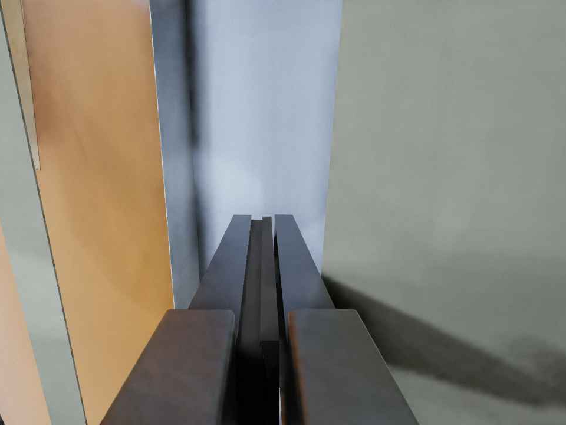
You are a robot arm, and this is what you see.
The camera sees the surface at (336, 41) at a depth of 0.075 meters.
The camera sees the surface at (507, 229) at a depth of 0.041 meters.
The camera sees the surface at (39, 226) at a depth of 0.061 meters.
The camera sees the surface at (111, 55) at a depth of 0.133 meters.
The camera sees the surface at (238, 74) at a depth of 0.093 meters.
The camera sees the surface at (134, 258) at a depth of 0.162 meters.
